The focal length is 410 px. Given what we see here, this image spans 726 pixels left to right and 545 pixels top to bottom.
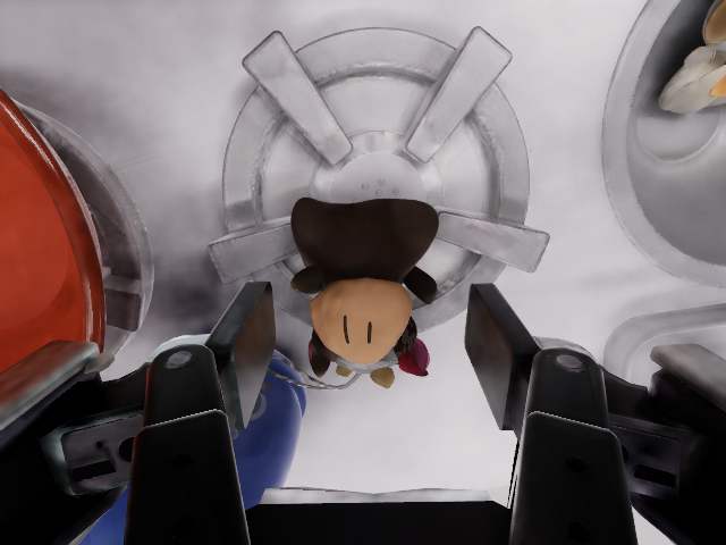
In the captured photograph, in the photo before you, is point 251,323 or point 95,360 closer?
point 95,360

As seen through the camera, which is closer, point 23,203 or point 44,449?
point 44,449

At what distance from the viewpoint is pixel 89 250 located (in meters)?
0.11

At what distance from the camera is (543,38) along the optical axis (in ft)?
0.55

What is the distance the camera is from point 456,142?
17.3cm

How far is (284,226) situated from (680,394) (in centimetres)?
13.2

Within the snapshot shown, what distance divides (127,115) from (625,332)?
0.25 meters

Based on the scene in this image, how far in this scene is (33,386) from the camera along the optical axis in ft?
0.20

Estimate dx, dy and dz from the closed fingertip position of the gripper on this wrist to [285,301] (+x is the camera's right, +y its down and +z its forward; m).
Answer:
(-0.037, 0.004, 0.060)

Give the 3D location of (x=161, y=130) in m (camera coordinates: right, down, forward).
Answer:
(-0.085, -0.060, 0.172)

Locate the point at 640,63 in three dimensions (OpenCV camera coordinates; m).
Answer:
(0.115, -0.087, 0.170)

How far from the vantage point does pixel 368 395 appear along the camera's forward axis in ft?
0.71

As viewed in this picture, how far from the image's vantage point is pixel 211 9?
16.0 centimetres

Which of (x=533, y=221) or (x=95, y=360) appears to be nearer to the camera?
(x=95, y=360)

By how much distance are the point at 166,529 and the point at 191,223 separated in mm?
162

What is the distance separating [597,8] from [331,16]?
10.7 centimetres

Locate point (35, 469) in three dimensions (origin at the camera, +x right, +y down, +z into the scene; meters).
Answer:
(-0.056, 0.034, 0.070)

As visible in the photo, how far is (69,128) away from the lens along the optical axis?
171 millimetres

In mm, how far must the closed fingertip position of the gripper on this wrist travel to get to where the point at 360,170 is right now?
66

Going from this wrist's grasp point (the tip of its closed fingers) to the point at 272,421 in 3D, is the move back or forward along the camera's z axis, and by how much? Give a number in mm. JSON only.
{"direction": "forward", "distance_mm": 31}

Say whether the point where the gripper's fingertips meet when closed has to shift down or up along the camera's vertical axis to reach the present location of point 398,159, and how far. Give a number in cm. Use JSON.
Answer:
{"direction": "up", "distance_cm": 5.5}

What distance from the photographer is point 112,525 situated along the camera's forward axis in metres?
0.11

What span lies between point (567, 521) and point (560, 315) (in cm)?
18.2

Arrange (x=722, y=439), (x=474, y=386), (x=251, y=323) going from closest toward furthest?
(x=722, y=439) → (x=251, y=323) → (x=474, y=386)

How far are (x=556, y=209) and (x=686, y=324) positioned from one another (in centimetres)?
8.5

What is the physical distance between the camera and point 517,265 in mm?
171

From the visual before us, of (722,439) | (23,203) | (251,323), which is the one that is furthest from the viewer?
(23,203)
